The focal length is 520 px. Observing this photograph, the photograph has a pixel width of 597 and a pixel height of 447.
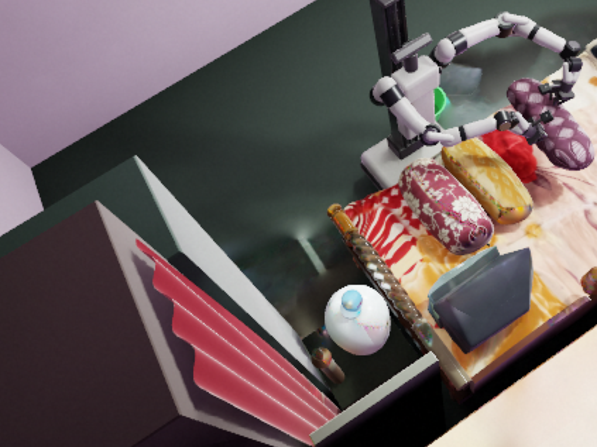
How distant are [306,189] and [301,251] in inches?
16.00

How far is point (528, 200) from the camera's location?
214.1 centimetres

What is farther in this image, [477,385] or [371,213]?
[371,213]

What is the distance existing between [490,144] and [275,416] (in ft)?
6.069

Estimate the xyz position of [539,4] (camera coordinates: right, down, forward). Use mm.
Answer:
(1594, -1446, 3321)

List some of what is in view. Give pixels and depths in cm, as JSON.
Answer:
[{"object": "brown bottle", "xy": [332, 370], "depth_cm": 207.1}, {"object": "dark grey angular block", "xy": [493, 296], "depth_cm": 185.1}, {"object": "maroon floral bolster pillow", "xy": [429, 195], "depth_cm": 219.5}, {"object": "white round container", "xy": [346, 310], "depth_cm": 205.7}]

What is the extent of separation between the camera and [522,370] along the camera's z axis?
92.37 inches

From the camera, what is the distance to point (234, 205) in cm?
318.8

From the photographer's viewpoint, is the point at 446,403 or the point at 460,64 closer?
the point at 446,403

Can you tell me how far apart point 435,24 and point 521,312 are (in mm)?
2334

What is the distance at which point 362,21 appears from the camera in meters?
3.660

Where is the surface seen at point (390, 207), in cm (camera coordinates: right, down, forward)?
(43.0, -7.3, 241.7)

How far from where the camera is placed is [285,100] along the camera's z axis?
11.436 feet

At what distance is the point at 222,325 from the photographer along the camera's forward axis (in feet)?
3.509

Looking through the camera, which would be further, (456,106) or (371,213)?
(456,106)

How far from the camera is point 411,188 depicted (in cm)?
225.8

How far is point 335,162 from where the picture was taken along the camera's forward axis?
10.321 ft

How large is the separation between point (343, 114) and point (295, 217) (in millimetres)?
778
